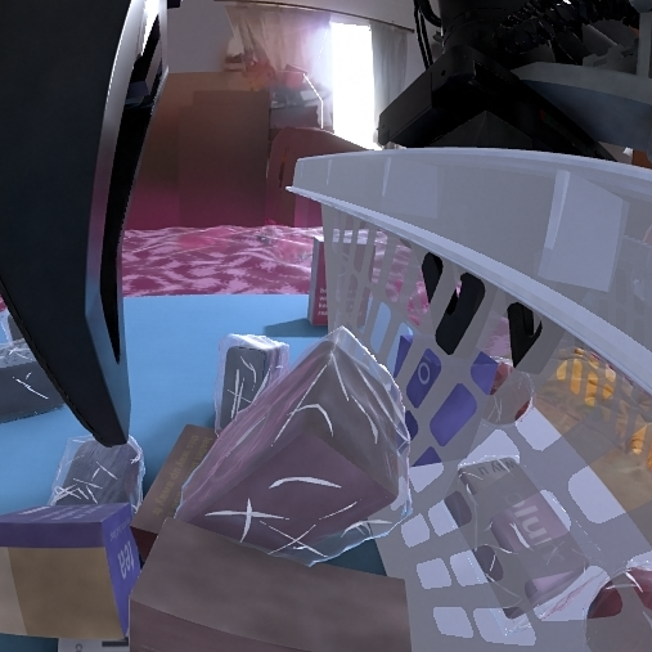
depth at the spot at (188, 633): 5.1 cm
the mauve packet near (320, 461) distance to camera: 5.8 cm
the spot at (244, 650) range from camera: 5.2 cm
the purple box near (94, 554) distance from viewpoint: 5.9 cm
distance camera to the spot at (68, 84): 2.0 cm
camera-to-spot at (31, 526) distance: 5.6 cm
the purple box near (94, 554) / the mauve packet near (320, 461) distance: 5.7 cm
